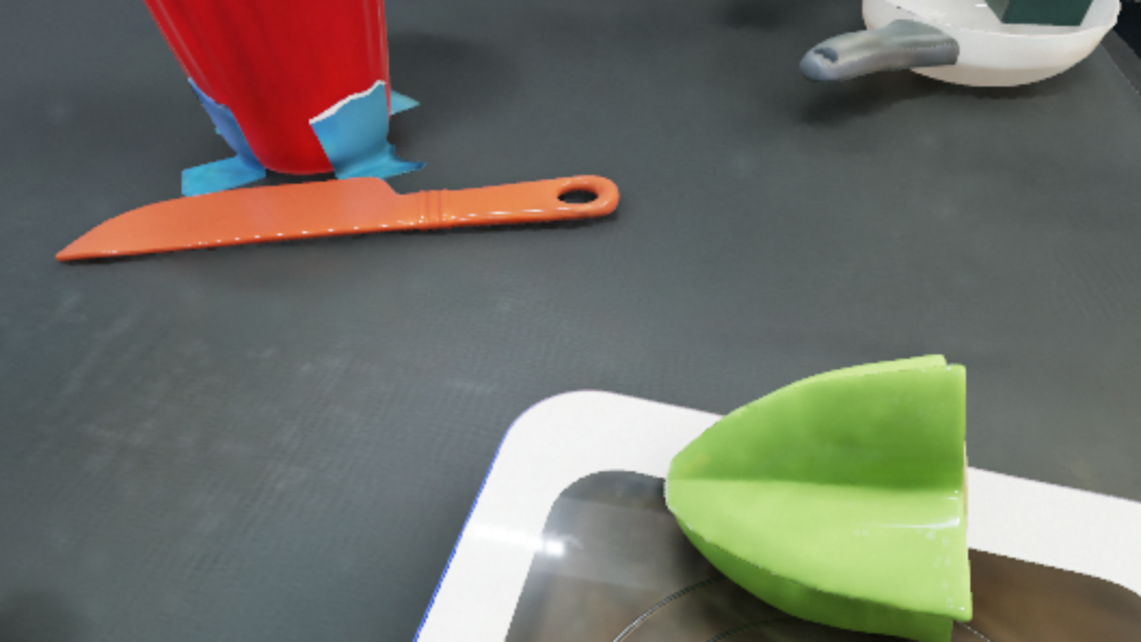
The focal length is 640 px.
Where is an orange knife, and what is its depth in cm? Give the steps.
Pixel: (355, 204)
Edges: (91, 229), (615, 186)
Apparent span = √((615 − 91)² + (229 − 186)²) = 526 px
Actual span ≈ 19.3 cm
Depth = focal length × actual span ÷ apparent span = 640 × 19.3 ÷ 526 = 23.5 cm
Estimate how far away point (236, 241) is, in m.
0.23
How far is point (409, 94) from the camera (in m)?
0.31
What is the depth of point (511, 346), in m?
0.20
